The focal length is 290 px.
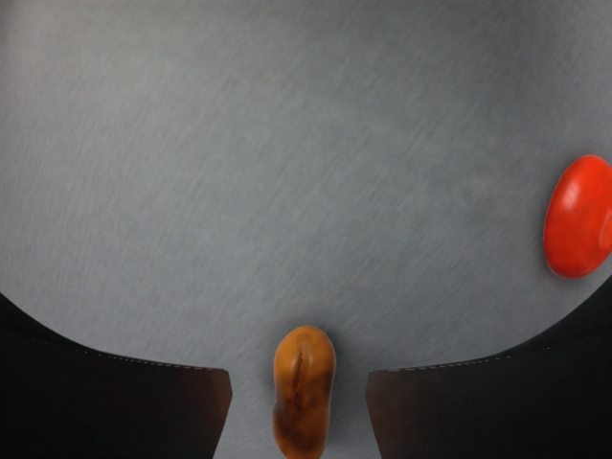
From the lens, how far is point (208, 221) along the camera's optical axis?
8.3 centimetres

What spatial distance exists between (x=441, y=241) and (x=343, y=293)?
36mm

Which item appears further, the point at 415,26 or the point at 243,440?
the point at 243,440

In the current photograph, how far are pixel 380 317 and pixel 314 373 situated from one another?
3.2 centimetres

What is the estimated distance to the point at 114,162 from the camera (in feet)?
0.247

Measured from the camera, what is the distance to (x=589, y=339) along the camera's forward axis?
1.4 centimetres

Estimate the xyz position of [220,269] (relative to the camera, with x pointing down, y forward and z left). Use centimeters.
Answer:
(1.3, 8.8, 2.6)

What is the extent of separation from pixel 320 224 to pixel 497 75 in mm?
74

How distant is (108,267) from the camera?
0.286 feet

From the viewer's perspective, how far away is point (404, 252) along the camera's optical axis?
88 millimetres

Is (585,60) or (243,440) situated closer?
(585,60)

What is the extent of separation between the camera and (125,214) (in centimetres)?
8.1

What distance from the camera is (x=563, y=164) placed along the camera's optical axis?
0.078 meters

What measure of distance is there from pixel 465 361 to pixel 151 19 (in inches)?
4.23

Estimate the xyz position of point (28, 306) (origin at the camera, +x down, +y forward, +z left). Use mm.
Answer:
(38, 94, 136)

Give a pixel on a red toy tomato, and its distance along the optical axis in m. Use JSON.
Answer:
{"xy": [587, 235], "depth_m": 0.071}

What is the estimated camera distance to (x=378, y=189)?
0.081 meters

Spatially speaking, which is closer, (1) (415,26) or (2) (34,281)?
(1) (415,26)
